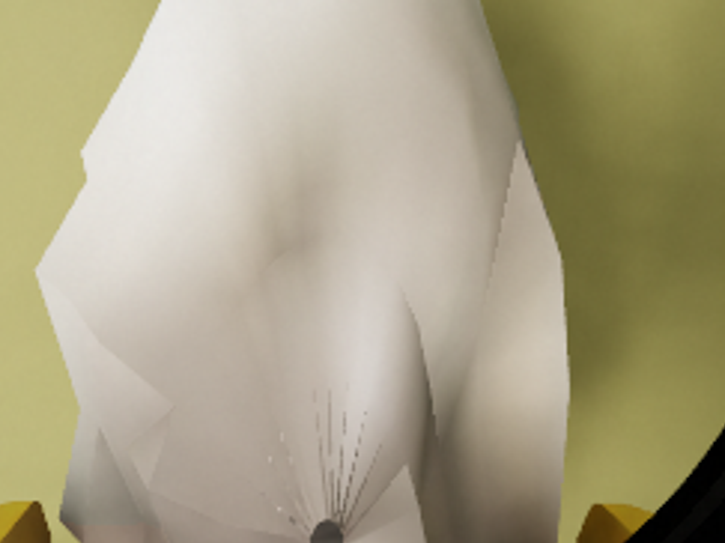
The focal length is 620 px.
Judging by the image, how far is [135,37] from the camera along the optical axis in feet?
0.61

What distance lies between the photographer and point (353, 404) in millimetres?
93

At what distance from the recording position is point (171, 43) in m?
0.10

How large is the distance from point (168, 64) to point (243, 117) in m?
0.01

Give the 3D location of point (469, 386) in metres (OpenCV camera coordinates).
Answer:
(0.016, 0.019, 0.103)

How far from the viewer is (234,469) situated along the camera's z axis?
0.09 meters

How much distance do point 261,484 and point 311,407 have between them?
0.01 metres

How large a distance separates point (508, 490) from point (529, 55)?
0.14 m

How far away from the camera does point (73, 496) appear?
10.1 centimetres

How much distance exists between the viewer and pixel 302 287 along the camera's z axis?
10.2 cm

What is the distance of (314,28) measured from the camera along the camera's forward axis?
0.317ft

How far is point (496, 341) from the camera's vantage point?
0.341ft

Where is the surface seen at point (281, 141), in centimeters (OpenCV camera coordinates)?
(-1.4, -2.1, 10.0)

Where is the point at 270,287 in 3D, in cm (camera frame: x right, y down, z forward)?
(-1.7, 0.3, 10.3)

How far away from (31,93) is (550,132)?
165 millimetres

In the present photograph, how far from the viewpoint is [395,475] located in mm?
91
